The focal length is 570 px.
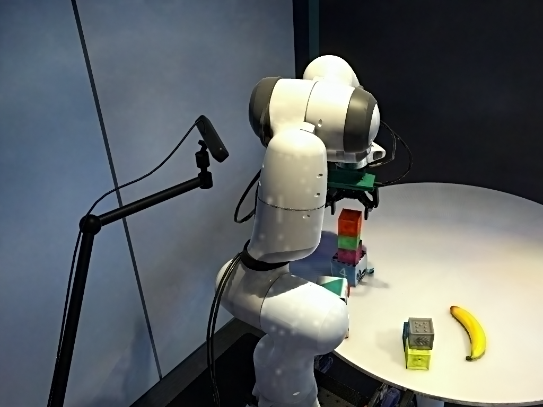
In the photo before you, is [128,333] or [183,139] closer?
[183,139]

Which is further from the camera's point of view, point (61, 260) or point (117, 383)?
point (117, 383)

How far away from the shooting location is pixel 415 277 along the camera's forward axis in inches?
66.41

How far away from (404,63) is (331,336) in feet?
5.25

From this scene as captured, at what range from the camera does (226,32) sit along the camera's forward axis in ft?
6.69

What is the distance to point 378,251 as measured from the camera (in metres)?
1.80

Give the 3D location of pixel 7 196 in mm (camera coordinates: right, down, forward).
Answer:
(-726, -18, 1572)

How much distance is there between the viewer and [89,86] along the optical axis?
167.1 centimetres

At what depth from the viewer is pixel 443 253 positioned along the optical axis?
1.78m

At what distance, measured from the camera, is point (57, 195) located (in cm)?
169.5

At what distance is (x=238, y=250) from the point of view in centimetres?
249.8

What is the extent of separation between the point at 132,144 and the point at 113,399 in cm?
98.9

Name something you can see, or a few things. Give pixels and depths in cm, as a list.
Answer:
- grey block [415, 335]: 136.1 cm
- red-orange block [354, 218]: 154.6 cm
- magenta block [343, 254]: 162.8 cm
- light green block [413, 362]: 138.9 cm
- yellow banana [471, 328]: 145.9 cm

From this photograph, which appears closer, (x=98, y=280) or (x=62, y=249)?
(x=62, y=249)

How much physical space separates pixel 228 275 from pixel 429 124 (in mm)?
1585

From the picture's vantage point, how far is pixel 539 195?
83.98 inches

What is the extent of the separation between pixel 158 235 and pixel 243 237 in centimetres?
51.0

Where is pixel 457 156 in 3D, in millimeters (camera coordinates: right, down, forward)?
(740, -187, 2278)
